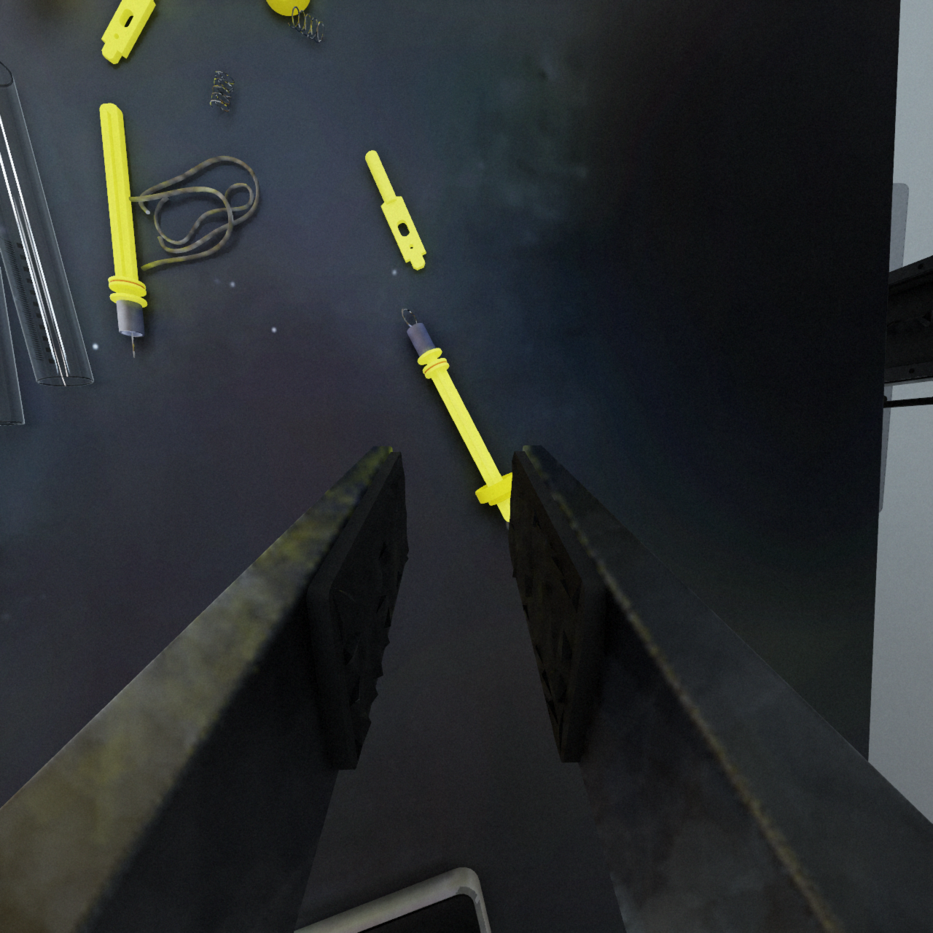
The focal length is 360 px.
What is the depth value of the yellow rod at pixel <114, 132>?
~0.170 metres

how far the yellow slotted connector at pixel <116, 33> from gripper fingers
~0.280 metres

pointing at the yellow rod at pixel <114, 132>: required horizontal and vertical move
Left 0.161 metres / up 0.126 metres

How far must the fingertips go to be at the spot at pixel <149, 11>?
~0.280 metres

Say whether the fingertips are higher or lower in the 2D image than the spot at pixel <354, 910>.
Higher

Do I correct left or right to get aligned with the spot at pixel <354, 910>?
Left

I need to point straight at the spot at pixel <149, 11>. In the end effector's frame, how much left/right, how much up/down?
Left 0.143 metres / up 0.179 metres

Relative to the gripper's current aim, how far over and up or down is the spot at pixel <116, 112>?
Left 0.160 metres / up 0.135 metres

